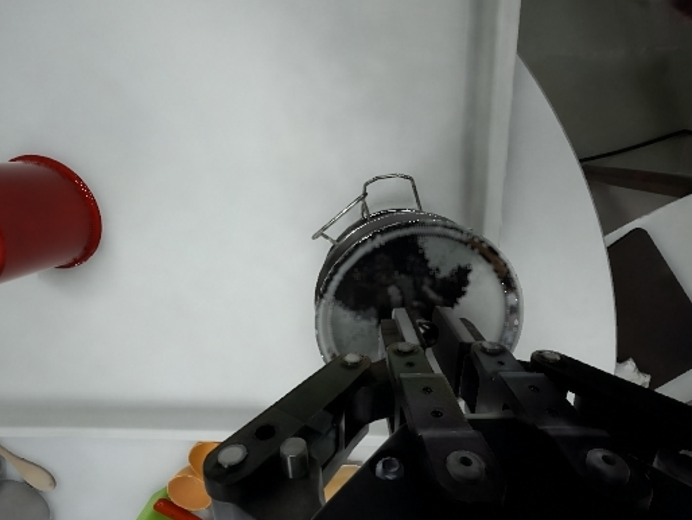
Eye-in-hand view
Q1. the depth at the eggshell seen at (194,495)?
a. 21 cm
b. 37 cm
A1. b. 37 cm

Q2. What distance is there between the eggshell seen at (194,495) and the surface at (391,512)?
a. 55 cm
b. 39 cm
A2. b. 39 cm

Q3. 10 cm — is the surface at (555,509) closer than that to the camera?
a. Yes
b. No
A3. a. Yes

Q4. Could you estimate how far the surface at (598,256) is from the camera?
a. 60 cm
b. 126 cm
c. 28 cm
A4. c. 28 cm

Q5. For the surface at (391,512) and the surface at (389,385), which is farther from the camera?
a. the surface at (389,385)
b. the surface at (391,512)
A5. a. the surface at (389,385)

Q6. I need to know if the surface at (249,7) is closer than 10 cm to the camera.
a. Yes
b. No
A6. b. No

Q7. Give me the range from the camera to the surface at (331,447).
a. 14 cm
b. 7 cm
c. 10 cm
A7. c. 10 cm

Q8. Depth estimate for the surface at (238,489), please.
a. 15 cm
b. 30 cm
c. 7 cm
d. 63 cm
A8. c. 7 cm

